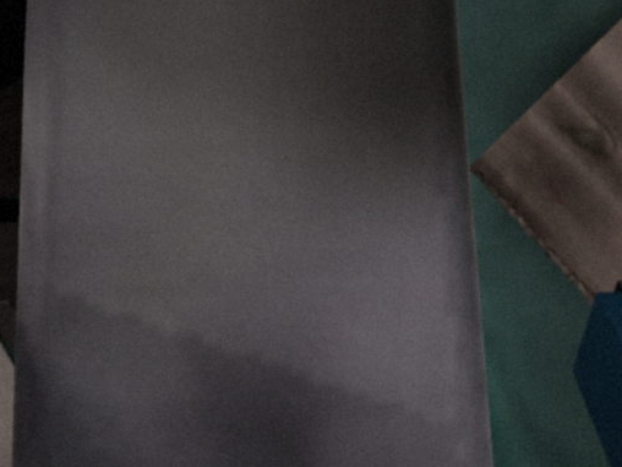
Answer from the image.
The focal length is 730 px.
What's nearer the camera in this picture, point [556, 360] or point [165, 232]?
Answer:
Point [165, 232]
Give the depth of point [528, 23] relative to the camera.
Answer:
21.1cm
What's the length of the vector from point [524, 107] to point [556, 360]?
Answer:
7.7cm
